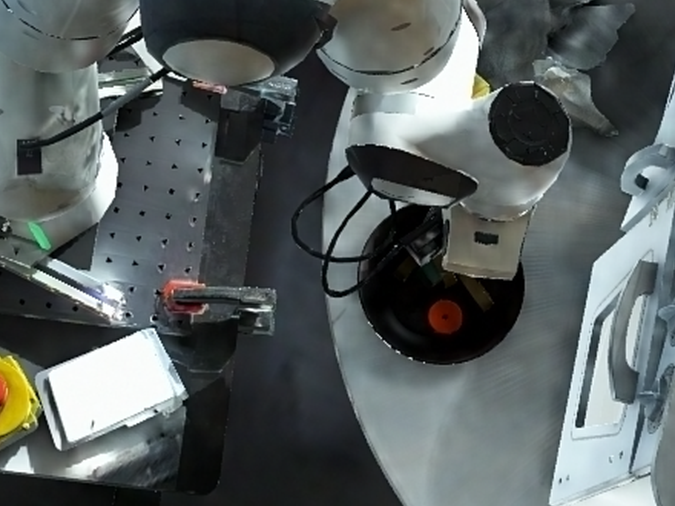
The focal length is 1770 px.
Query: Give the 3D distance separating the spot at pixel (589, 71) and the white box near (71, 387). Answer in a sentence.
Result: The distance is about 2.2 feet.
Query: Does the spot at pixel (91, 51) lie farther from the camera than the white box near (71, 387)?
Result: nope
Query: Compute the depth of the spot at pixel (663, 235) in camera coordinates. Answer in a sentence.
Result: Its depth is about 5.0 feet.
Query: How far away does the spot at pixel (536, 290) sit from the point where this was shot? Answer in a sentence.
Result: It's 6.1 feet away.
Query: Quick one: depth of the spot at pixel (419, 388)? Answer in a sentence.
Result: The camera is 6.0 feet from the spot at pixel (419, 388).
